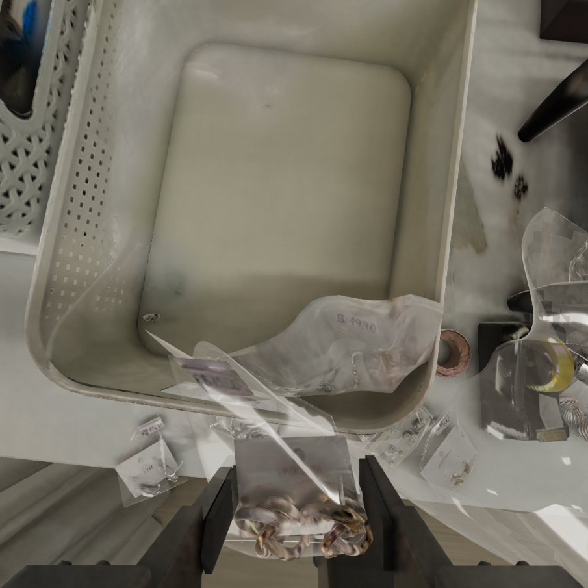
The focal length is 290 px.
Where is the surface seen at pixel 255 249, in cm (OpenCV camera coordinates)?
(-3.9, -4.5, 30.8)

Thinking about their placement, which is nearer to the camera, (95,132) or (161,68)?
(95,132)

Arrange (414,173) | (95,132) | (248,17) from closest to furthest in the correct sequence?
(95,132) < (414,173) < (248,17)

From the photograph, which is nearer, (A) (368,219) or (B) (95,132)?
(B) (95,132)

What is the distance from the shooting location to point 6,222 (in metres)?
0.198

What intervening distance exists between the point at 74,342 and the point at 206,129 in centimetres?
24.5

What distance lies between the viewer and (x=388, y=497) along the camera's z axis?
96mm

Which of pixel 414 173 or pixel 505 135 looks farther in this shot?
pixel 505 135

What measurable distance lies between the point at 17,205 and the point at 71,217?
0.107 ft

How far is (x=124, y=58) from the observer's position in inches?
10.12

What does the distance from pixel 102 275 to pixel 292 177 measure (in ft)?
0.670

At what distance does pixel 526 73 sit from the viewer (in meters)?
0.316

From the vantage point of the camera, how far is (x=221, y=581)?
132.1 cm

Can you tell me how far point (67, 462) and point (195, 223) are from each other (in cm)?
27.4

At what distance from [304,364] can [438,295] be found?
101mm

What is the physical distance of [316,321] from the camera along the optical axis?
179 millimetres

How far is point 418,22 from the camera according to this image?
273 mm

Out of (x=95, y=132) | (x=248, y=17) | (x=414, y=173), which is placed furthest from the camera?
(x=248, y=17)

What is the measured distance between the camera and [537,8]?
323mm

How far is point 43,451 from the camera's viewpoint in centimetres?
30.1

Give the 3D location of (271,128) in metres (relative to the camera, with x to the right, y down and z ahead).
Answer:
(-0.023, -0.177, 0.321)

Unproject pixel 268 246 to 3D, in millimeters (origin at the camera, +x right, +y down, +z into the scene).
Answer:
(-26, -49, 308)

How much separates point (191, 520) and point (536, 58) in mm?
500
